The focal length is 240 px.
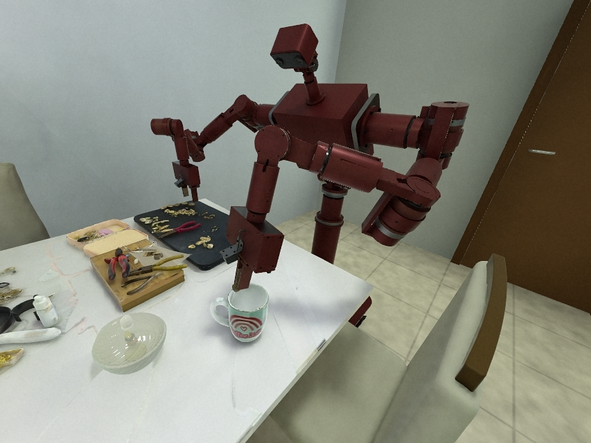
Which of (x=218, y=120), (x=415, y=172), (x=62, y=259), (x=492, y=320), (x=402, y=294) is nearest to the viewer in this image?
(x=492, y=320)

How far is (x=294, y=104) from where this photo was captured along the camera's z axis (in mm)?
839

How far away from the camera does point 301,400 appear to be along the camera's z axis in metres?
0.673

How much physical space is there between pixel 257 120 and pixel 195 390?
0.960 meters

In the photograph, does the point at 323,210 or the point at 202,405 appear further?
the point at 323,210

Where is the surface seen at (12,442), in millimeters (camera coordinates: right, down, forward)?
(-417, 325, 321)

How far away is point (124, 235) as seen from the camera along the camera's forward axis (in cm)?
78.7

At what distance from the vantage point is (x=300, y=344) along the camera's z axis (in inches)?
20.77

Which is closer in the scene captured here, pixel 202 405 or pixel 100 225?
pixel 202 405

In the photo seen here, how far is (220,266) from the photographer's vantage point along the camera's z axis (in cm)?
73.4

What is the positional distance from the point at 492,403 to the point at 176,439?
1.498 m

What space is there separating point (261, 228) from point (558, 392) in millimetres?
1845

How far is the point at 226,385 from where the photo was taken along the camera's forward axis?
431 millimetres

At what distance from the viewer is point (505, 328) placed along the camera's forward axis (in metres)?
1.648

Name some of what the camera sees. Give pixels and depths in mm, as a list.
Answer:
- lidded bowl [133, 336]: 402 mm
- wooden box [147, 291]: 572 mm
- green mug [254, 306]: 555 mm
- black mat [204, 259]: 708 mm

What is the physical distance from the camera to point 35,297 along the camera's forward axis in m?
0.455

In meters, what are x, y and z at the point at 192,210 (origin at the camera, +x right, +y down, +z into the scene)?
(-0.443, -0.047, 0.983)

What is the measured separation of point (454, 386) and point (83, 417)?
0.554m
